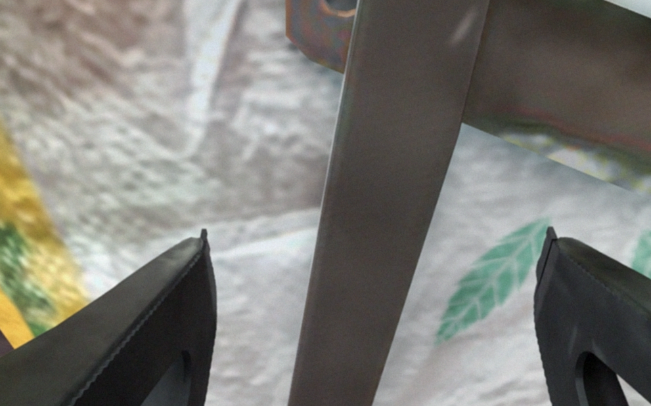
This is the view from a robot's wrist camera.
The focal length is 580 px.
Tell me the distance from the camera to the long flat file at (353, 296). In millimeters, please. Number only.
136
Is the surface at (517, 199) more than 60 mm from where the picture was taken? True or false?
True
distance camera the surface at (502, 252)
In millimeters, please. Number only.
141
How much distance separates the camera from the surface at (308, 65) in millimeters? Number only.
118
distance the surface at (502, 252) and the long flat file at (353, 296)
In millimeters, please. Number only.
39
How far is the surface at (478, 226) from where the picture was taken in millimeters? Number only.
138
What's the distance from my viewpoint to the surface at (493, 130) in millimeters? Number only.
119
